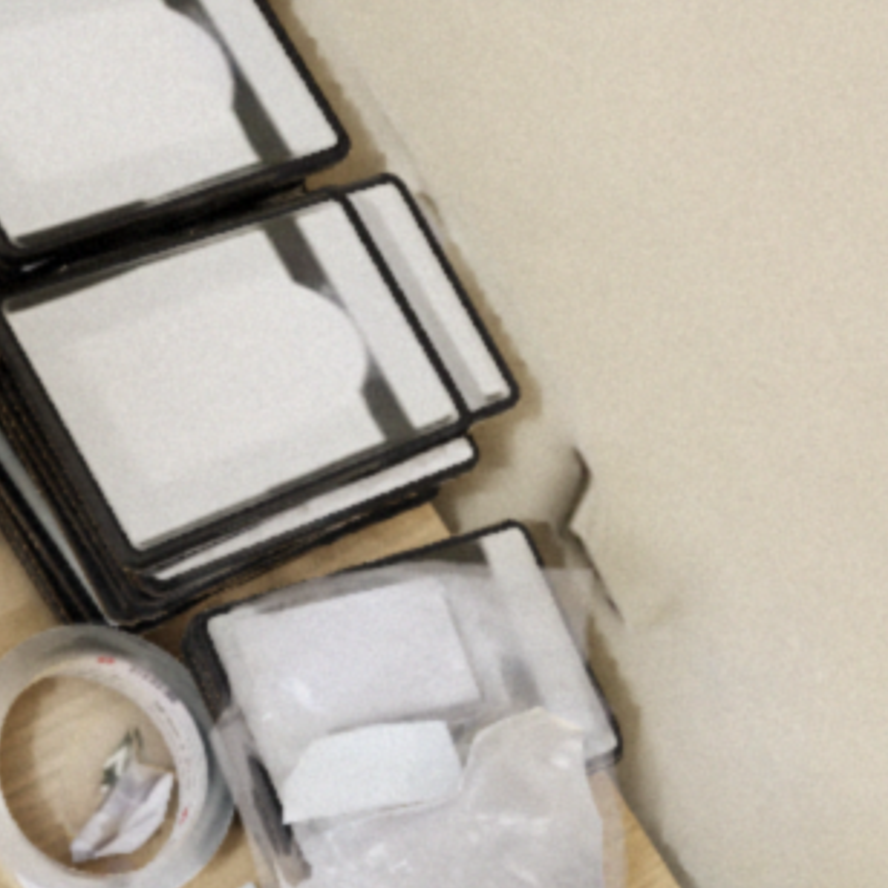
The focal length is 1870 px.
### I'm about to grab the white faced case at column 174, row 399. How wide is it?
0.104 metres.

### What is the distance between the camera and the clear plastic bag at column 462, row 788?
0.621 metres.

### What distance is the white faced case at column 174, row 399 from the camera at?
0.620 metres.

